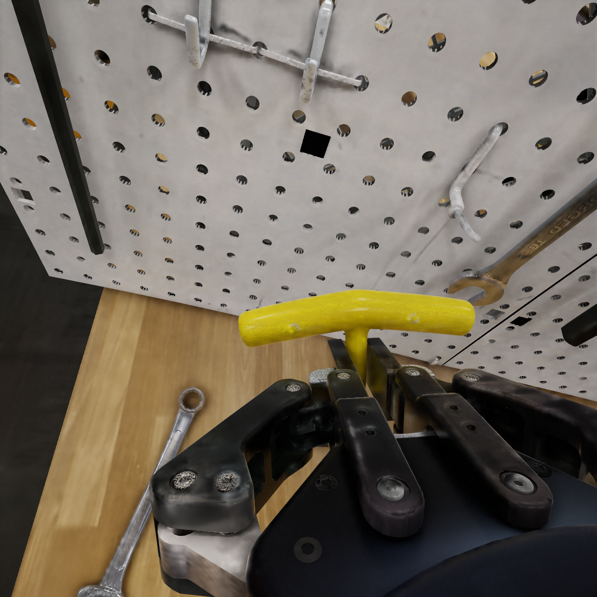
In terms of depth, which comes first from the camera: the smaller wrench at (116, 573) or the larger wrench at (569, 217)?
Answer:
the larger wrench
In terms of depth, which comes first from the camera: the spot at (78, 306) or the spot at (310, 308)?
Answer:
the spot at (310, 308)
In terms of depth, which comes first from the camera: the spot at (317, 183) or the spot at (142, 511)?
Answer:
the spot at (317, 183)
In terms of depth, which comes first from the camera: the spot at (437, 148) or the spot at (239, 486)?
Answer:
the spot at (239, 486)
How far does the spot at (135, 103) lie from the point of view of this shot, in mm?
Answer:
197 mm
